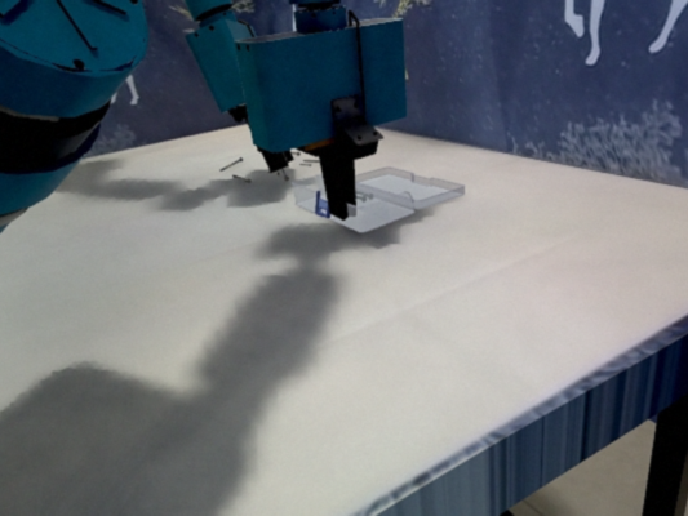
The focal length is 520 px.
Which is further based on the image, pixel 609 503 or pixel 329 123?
pixel 609 503

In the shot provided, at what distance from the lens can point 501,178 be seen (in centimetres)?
58.0

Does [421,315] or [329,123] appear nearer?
[421,315]

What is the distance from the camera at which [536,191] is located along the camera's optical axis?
1.732 feet

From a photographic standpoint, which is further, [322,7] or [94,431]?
[322,7]

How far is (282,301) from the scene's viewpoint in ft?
1.271

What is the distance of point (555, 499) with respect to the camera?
1.035 m

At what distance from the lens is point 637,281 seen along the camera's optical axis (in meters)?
0.346

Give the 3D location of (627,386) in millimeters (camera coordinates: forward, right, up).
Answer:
(276, 153, -69)

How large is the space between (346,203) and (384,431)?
0.272 meters

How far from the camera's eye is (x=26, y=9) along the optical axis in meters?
0.162

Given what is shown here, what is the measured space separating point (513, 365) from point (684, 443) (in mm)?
318

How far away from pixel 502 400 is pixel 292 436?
0.352 ft

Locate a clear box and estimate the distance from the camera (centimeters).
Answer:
(400,188), 58.9 centimeters

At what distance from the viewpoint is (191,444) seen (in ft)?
0.864

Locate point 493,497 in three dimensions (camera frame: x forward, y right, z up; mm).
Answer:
(250, 73, -116)

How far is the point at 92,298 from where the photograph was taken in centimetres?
43.5

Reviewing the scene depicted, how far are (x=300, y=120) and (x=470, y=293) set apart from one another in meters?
0.192
